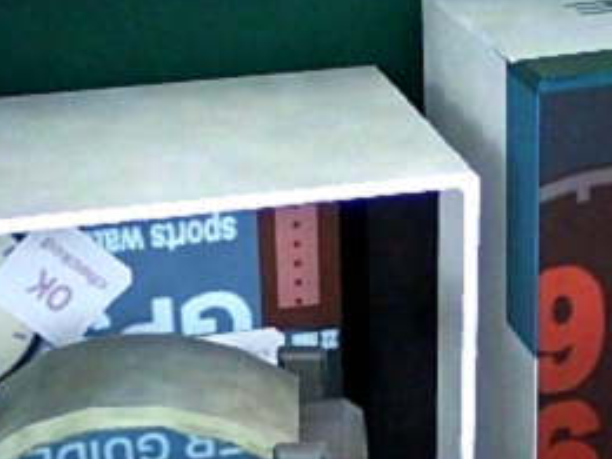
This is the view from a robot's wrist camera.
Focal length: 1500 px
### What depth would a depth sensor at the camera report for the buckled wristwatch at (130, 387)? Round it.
18 cm or so.

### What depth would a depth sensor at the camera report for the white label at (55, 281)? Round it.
28 cm or so.

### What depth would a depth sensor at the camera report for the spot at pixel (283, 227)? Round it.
28 cm or so.

